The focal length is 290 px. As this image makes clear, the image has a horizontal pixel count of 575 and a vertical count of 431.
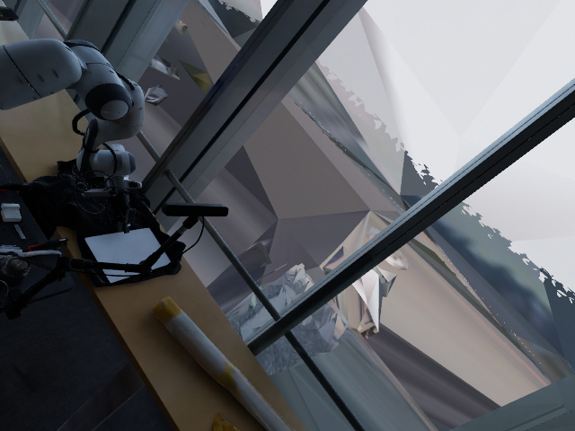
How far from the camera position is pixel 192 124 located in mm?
1392

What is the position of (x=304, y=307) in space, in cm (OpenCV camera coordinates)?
(7.2, 40.0, 124.3)

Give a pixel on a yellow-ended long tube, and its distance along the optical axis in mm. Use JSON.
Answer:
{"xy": [245, 396], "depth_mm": 1066}

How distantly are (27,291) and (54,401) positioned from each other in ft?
2.865

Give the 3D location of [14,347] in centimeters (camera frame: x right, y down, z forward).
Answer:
(-125.7, 60.7, 131.9)

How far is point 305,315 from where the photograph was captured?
1.243 m

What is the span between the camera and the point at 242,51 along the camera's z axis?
126.2 centimetres

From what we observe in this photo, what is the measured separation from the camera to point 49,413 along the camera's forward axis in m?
1.253

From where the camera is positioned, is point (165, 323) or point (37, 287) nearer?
point (37, 287)

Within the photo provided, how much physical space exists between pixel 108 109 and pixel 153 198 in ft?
3.231

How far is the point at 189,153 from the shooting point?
4.976ft

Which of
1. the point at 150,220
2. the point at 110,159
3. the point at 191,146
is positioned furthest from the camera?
the point at 191,146

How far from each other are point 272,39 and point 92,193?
97.5 cm

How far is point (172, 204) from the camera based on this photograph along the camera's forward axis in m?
0.717

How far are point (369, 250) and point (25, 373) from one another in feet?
5.288

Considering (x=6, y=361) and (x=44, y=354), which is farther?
(x=44, y=354)

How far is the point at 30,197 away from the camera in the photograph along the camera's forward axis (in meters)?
1.044

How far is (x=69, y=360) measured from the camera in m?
1.431
